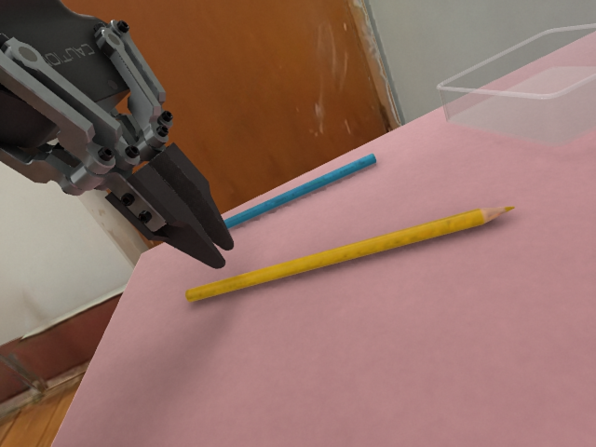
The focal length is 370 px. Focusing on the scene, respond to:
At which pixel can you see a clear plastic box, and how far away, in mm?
(511, 88), 278 mm

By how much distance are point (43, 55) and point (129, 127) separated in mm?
53

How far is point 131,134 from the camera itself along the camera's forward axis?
0.191 meters

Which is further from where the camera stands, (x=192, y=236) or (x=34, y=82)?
(x=192, y=236)

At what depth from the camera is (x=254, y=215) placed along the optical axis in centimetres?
27.7

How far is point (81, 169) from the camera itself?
14.1 centimetres

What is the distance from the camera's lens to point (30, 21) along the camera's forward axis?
14.3 centimetres

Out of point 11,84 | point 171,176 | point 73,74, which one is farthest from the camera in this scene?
point 171,176

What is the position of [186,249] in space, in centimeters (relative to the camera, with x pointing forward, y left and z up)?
(17.8, 5.3, -1.2)

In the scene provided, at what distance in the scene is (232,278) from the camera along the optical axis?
0.655 feet

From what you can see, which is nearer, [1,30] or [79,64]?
[1,30]

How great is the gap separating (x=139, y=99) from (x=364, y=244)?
12.5cm

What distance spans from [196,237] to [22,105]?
0.080m

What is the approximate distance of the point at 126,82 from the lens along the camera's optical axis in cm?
17.2

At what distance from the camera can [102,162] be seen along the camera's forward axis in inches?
5.52

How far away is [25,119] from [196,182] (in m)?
0.073

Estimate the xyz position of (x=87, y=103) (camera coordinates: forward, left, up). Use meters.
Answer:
(0.138, 0.078, 0.044)

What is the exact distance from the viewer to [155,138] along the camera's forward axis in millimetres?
174
